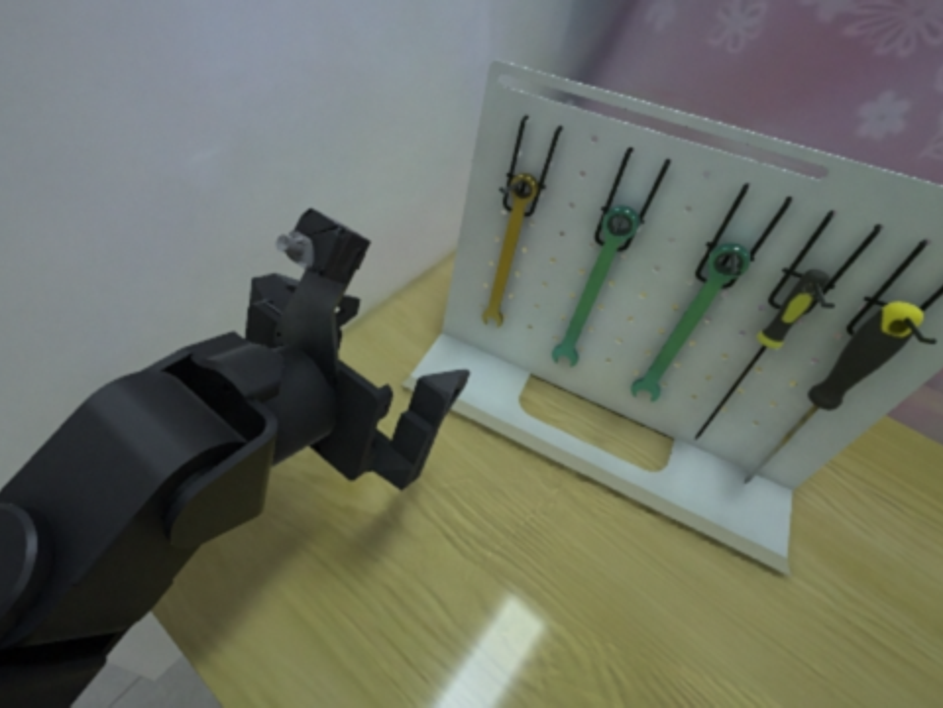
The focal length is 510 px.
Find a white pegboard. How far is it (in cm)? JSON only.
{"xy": [890, 201], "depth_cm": 30.3}
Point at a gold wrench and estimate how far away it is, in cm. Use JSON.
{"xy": [505, 250], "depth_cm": 44.1}
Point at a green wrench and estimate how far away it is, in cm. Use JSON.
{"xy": [678, 335], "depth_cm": 40.9}
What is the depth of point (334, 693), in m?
0.342
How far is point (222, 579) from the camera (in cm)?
38.2
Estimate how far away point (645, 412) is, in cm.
48.5
